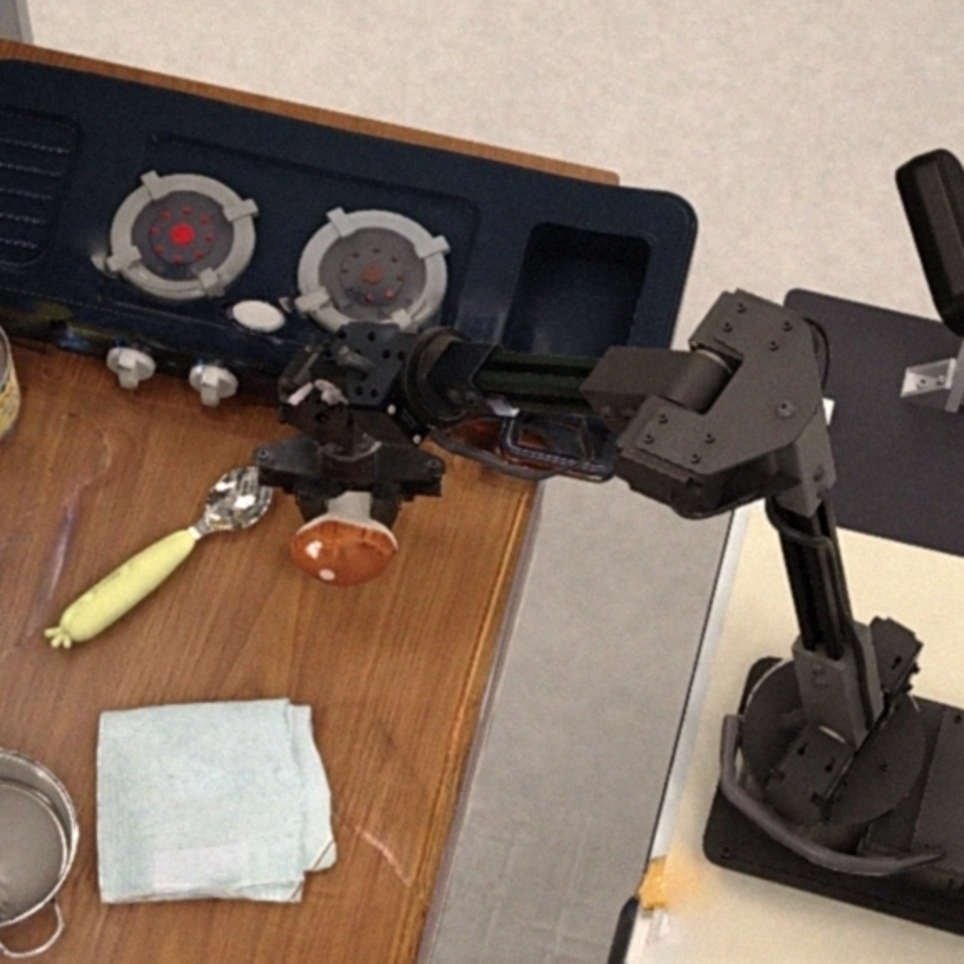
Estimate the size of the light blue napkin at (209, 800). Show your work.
True size ~ 12.4 cm
Edges: (97, 801), (329, 799)
Size in pixels = sqrt((329 - 97)**2 + (801 - 799)**2) = 232 px
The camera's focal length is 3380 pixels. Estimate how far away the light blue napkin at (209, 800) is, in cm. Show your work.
Depth = focal length * true size / size in pixels = 3380 * 12.4 / 232 = 180.7 cm
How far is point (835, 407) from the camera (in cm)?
193.5
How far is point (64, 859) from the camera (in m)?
1.80
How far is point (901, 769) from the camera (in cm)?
172.3
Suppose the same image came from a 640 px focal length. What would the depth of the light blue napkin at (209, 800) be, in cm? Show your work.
Depth = focal length * true size / size in pixels = 640 * 12.4 / 232 = 34.2 cm
